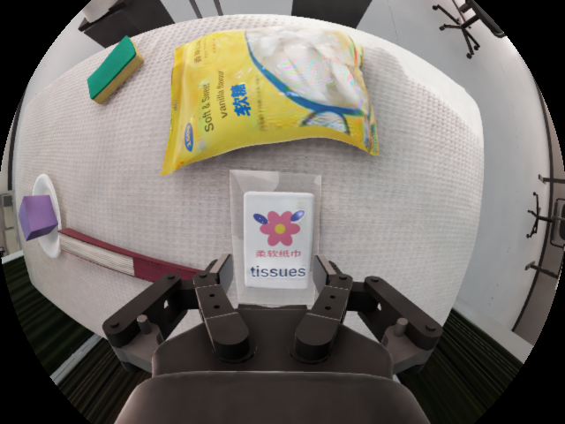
left or right from the gripper to the green sponge: left
camera range to the white packet: 19.4 centimeters
TCP advance needed to reach the folding fan: 5.4 centimeters
left or right from the gripper to pixel 405,118: right
axial distance tip to the green sponge: 4.4 centimeters
left/right shift for the folding fan: left 21.3 centimeters
